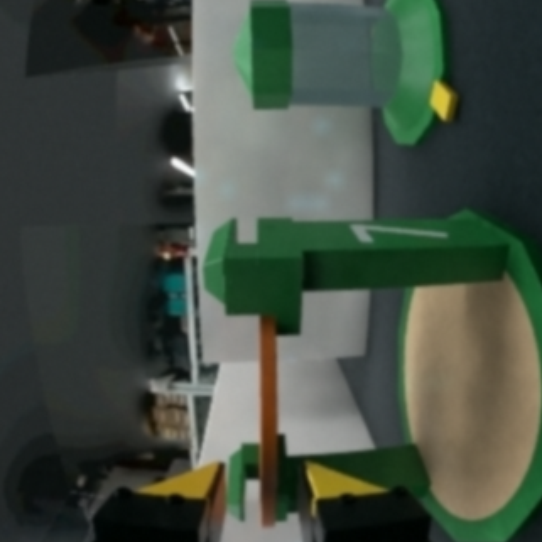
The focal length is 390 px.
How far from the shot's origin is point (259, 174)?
0.299 metres

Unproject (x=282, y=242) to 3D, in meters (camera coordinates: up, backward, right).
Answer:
(0.009, -0.123, 0.004)

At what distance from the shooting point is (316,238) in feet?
0.413

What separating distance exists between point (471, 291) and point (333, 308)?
185mm

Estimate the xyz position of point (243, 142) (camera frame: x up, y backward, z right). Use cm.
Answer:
(9.9, -29.2, -2.1)

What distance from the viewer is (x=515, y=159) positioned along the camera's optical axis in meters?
0.121

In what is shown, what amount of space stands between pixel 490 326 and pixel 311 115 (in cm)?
21.9

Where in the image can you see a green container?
(397, 34)

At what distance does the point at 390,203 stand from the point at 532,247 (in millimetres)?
165

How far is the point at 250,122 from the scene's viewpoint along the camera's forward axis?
0.288 m

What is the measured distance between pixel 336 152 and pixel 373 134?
36mm

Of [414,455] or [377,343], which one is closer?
[414,455]

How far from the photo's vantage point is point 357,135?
295 millimetres

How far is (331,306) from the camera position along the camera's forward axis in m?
0.328

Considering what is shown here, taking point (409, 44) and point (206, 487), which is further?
point (409, 44)

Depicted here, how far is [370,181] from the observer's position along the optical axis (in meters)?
0.305

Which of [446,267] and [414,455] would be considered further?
[414,455]

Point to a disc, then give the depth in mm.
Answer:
(267,346), 114 mm

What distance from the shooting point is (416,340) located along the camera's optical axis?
0.208m
